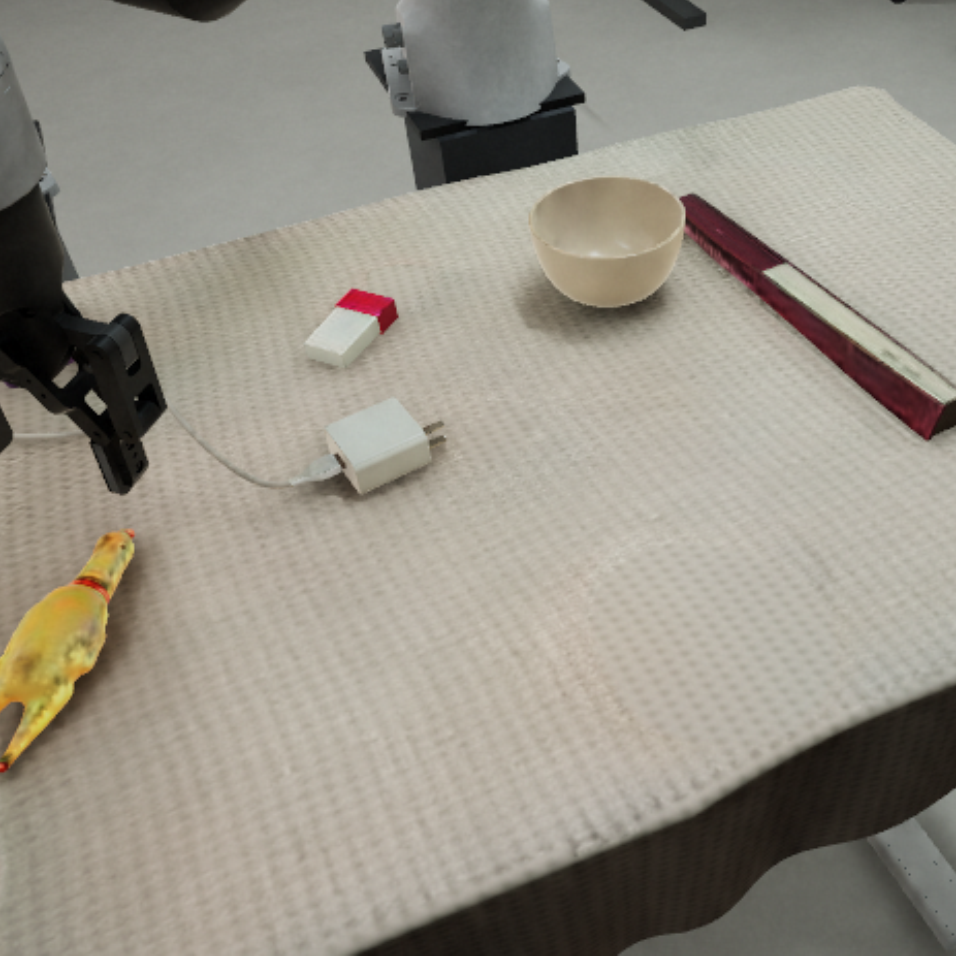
Q1. Which is the far one, the beige bowl at x=583, y=259 or the yellow rubber chicken at x=65, y=636?
A1. The beige bowl.

Q2. Tell me how far into the scene the white charger plug at x=387, y=444 sits, measured from the camera.
A2. ~27.2 inches.

Q3. Camera-to-red-white block at x=347, y=339 range?
A3. ~31.1 inches.

Q4. Would a 2 inches slot accommodate the beige bowl at x=583, y=259 widthwise? (Y/N)
A4. N.

